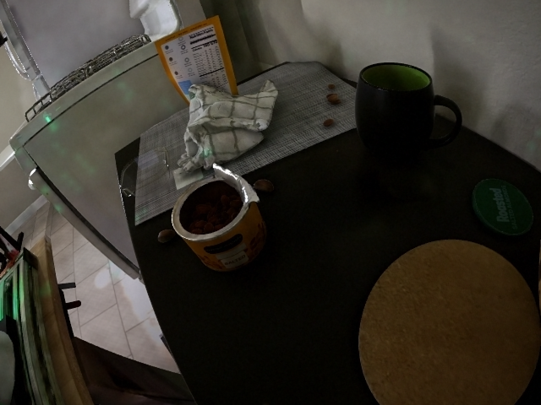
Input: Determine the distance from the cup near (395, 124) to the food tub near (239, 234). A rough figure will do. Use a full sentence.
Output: The Euclidean distance from the cup near (395, 124) to the food tub near (239, 234) measures 20 centimetres.
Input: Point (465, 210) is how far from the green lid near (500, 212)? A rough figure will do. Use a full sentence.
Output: Point (465, 210) lies at a distance from the green lid near (500, 212) of about 5 centimetres.
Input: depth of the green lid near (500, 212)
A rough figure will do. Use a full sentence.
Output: The scene depth at the green lid near (500, 212) is 22 centimetres.
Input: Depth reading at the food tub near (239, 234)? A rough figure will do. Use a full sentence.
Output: The distance from the camera to the food tub near (239, 234) is 24 centimetres.
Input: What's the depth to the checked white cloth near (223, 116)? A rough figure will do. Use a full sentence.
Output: In camera coordinates, the checked white cloth near (223, 116) has a depth of 39 centimetres.
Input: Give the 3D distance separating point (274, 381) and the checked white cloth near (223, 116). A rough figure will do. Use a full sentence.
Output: Measured in 3D, the distance from point (274, 381) to the checked white cloth near (223, 116) is 35 centimetres.
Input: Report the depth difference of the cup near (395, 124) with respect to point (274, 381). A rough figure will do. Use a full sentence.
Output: The camera's distance to the cup near (395, 124) is greater than its distance to point (274, 381) by 7 centimetres.
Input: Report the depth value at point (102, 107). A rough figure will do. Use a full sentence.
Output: The camera's distance to point (102, 107) comes out to 56 centimetres.
